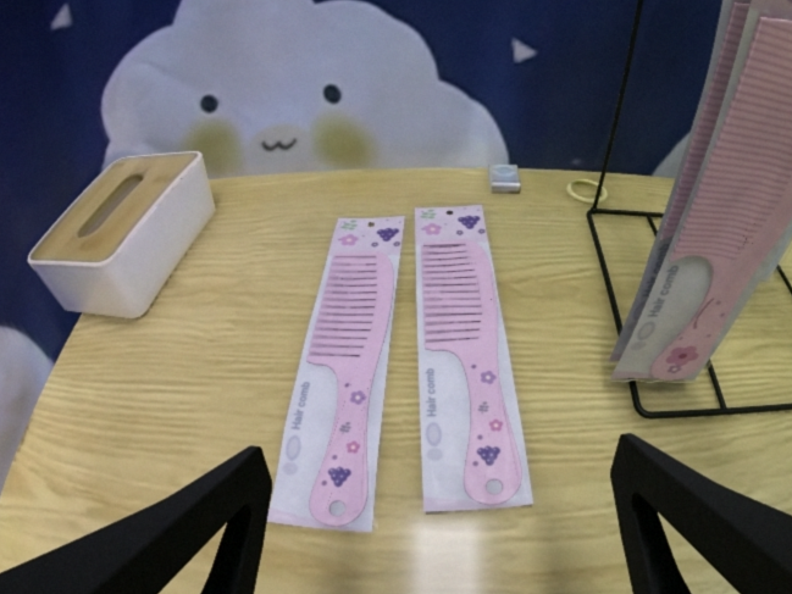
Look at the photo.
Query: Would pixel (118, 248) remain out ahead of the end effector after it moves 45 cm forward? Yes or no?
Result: No.
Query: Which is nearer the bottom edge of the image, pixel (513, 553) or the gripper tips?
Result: Pixel (513, 553) is nearer the bottom of the image than the gripper tips.
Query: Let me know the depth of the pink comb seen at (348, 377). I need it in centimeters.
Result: It's 28.7 cm away.
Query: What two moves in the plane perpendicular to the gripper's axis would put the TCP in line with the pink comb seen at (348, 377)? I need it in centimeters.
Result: It's 5.8 cm left and 8.2 cm down in the gripper's frame.
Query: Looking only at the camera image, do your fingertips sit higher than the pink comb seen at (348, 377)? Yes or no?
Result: No.
